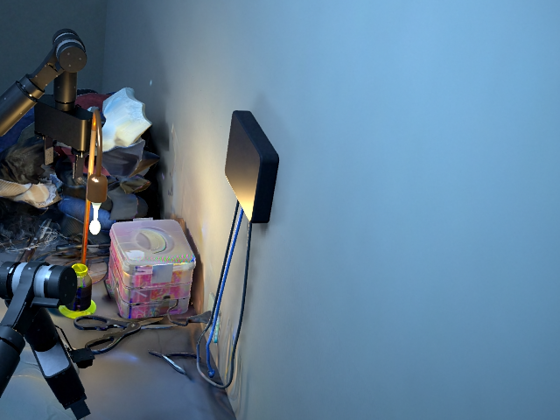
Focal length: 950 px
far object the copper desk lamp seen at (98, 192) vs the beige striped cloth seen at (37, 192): The beige striped cloth
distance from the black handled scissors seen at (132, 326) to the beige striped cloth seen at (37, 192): 0.44m
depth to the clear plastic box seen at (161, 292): 2.00m
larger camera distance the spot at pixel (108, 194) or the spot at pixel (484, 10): The spot at pixel (108, 194)
